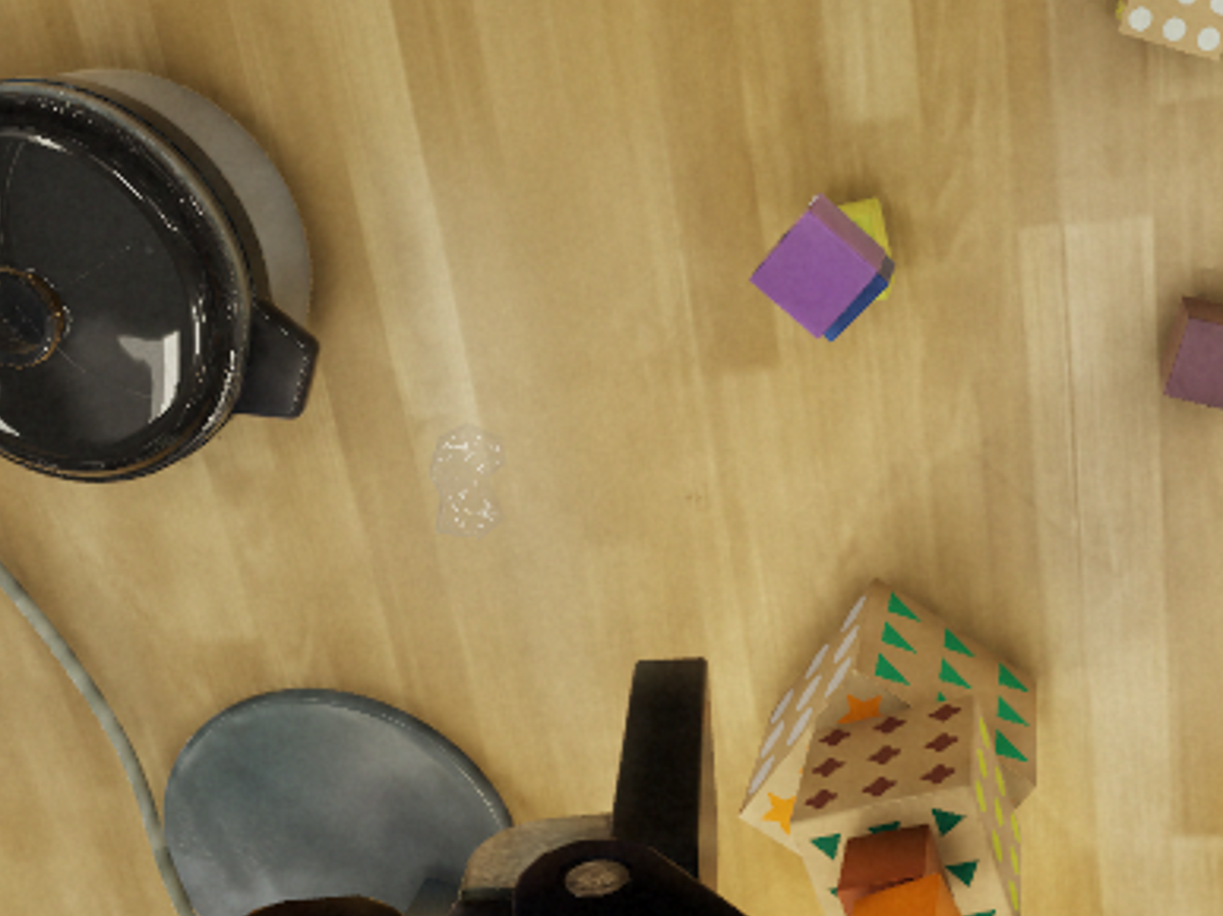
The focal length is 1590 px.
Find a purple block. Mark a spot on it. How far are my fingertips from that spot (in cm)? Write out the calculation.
Where the fingertips would meet: pixel (1100, 677), depth ~ 17.1 cm
Purple block: pixel (810, 260), depth ~ 43.1 cm
Forward = object depth - fingertip depth = 43.1 - 17.1 = 26.0 cm
Right of the fingertips ~ -2.3 cm
Down from the fingertips ~ -9.7 cm
Distance = sqrt(forward**2 + right**2 + down**2) = sqrt(26.0**2 + (-2.3)**2 + (-9.7)**2) = 27.8 cm
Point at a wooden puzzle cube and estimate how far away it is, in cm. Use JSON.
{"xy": [911, 753], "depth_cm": 46.6}
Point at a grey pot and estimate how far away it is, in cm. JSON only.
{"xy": [254, 235], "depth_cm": 48.8}
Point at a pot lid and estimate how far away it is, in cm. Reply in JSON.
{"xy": [127, 304], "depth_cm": 47.2}
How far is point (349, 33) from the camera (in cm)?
50.2
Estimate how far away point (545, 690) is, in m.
0.59
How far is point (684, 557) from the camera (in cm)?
56.1
